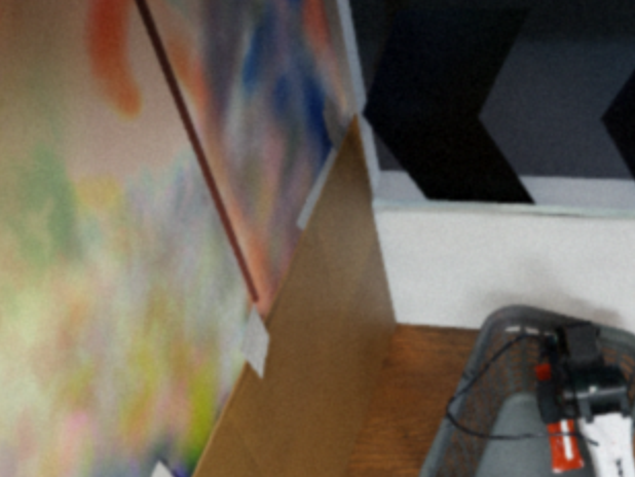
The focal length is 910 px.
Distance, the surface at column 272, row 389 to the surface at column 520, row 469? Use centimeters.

About 59 centimetres, straight-line.

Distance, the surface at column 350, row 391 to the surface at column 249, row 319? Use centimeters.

About 55 centimetres, straight-line.

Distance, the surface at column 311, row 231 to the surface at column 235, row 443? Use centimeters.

About 36 centimetres, straight-line.

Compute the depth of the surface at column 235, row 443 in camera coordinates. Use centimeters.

It's roughly 131 centimetres from the lens.

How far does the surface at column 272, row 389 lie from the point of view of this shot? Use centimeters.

Around 141 centimetres.

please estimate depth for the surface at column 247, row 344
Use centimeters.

Depth: 130 centimetres.

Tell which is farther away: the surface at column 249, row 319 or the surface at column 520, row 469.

The surface at column 520, row 469 is the farther one.

